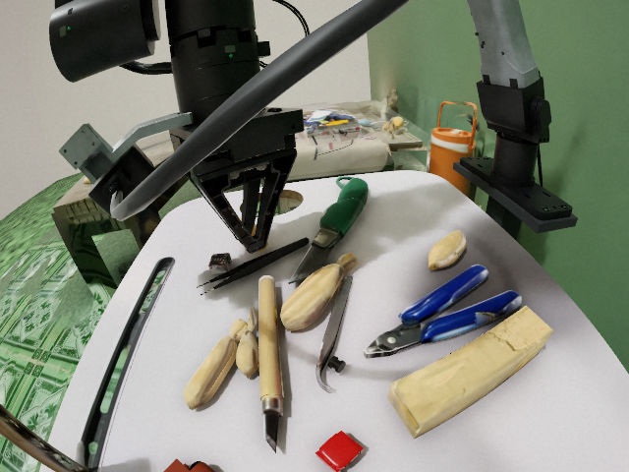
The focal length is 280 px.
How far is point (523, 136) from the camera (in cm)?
27.2
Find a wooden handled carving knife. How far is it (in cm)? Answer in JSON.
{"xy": [267, 393], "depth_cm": 12.6}
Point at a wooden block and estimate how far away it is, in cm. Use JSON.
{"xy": [421, 392], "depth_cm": 10.8}
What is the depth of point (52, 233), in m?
1.005
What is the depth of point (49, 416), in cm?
29.1
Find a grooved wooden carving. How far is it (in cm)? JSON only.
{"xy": [317, 282], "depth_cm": 19.2}
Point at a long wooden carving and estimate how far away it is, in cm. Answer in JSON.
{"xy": [204, 375], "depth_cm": 13.7}
